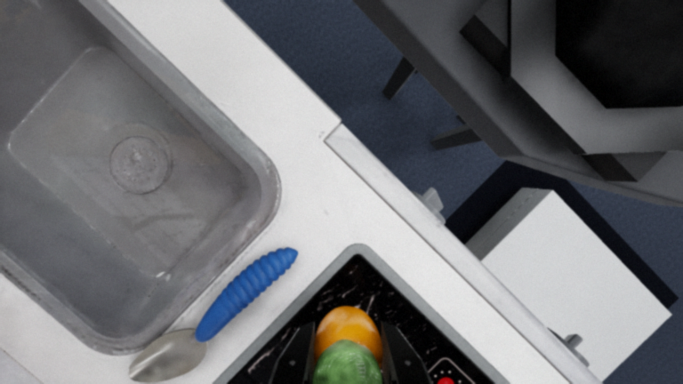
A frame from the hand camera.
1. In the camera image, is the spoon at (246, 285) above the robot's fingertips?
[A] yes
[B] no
A
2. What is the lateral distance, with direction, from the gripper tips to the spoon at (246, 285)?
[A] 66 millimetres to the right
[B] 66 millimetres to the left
B
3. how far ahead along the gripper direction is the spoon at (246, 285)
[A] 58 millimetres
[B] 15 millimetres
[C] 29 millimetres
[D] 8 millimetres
C
